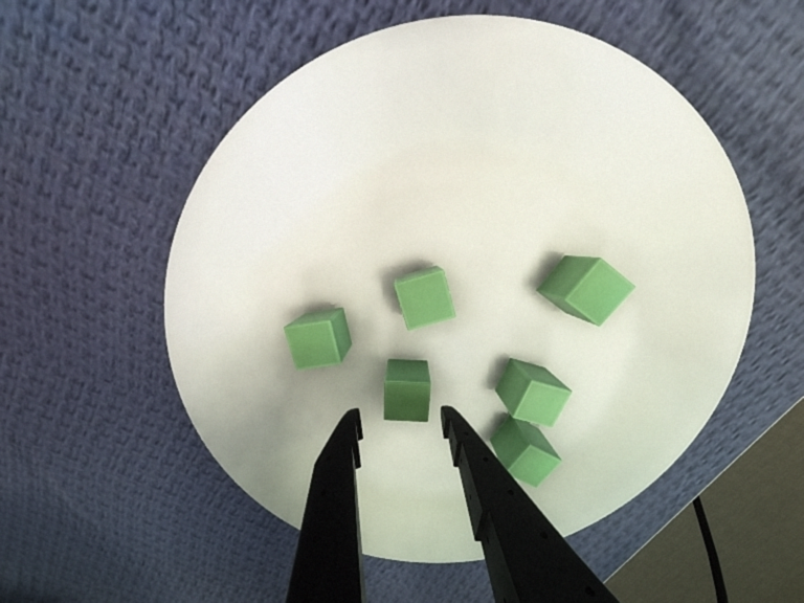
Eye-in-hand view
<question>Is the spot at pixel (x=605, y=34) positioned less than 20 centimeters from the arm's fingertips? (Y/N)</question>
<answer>Y</answer>
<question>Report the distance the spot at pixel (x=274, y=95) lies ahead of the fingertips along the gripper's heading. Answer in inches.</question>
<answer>1.2 inches</answer>
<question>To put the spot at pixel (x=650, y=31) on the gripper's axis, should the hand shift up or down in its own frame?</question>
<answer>up</answer>
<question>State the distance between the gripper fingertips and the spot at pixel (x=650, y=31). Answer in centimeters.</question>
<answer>17.3 centimeters</answer>
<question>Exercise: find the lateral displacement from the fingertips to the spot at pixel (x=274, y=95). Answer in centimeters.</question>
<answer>4.6 centimeters to the left</answer>
